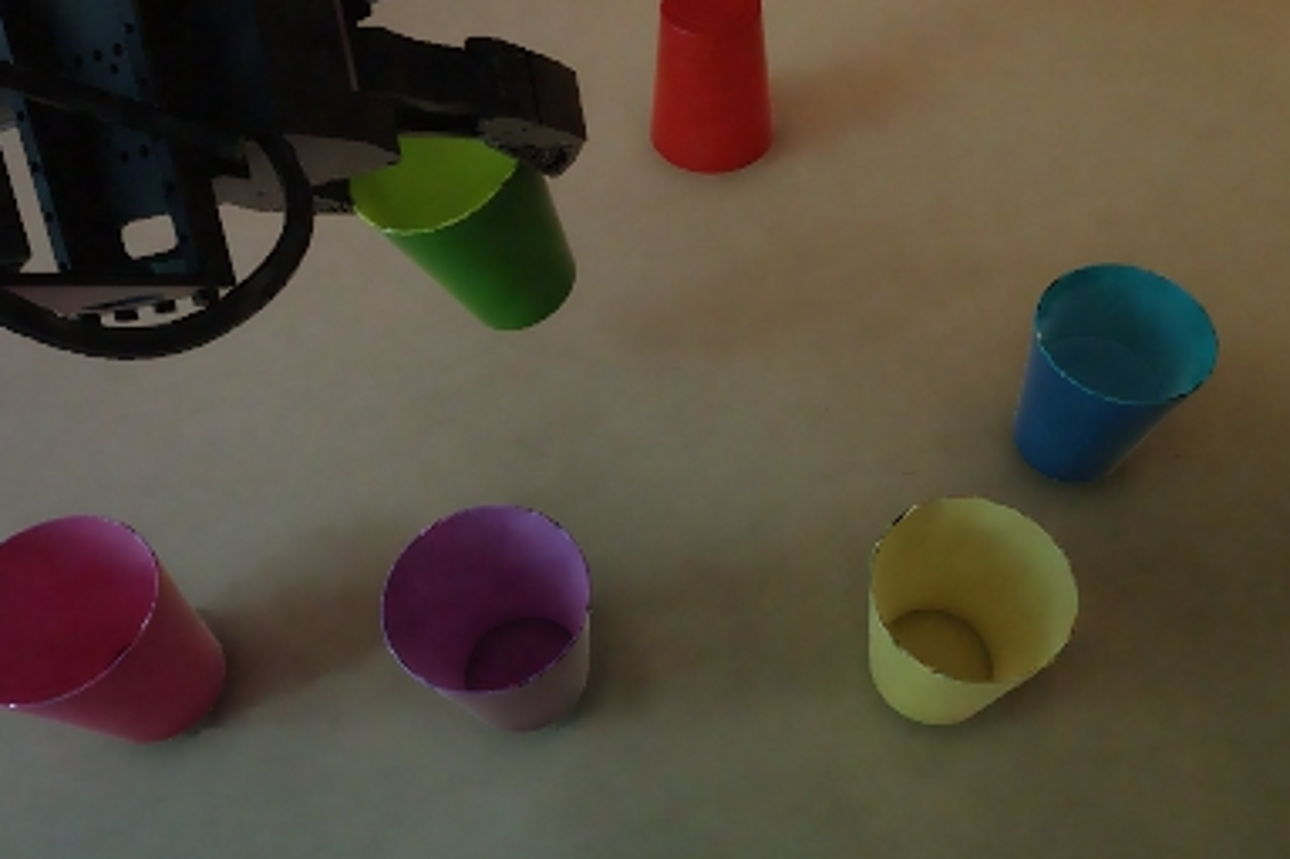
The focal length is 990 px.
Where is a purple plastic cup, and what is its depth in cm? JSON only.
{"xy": [490, 655], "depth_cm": 43.6}
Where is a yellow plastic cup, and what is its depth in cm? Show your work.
Position in the image: (961, 570)
Opposite edges: (973, 495), (973, 714)
Size in the image = 714 - 495 = 219 px
Physical size: about 8.5 cm
Depth = focal length * physical size / size in the image = 990 * 8.5 / 219 = 38.4 cm
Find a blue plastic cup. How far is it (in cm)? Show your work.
Position in the image: (1119, 321)
Opposite edges: (1014, 443), (1178, 285)
Size in the image = sqrt((1178 - 1014)^2 + (443 - 285)^2) = 228 px
Physical size: about 10.0 cm
Depth = focal length * physical size / size in the image = 990 * 10.0 / 228 = 43.4 cm
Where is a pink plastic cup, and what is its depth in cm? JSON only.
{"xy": [89, 638], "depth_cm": 42.2}
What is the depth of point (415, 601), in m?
0.39
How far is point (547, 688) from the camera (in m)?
0.37
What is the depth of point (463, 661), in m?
0.43
